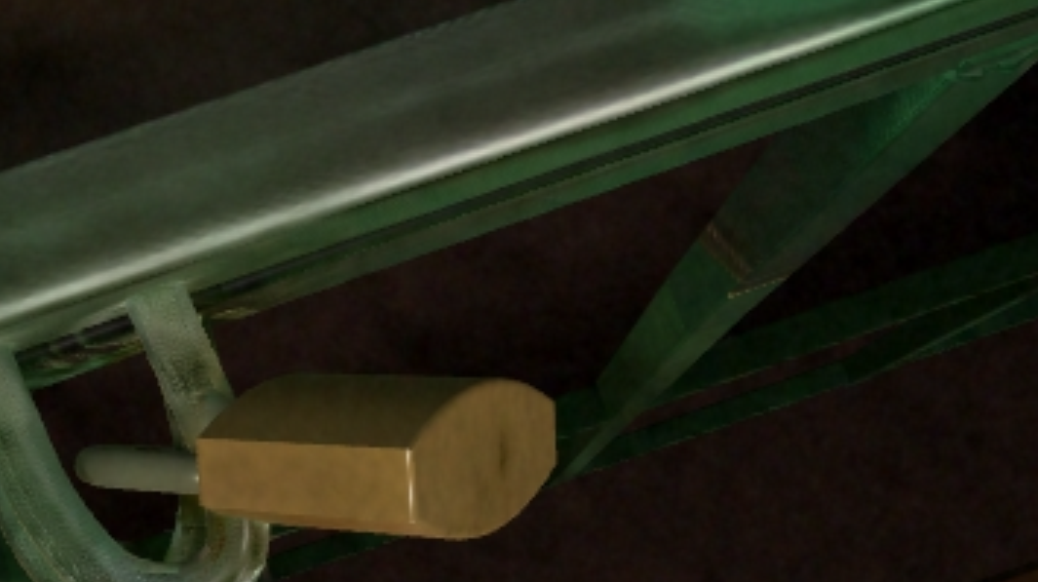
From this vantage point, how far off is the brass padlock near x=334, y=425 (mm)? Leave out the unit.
190
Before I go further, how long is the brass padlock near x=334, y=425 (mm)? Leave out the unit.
60
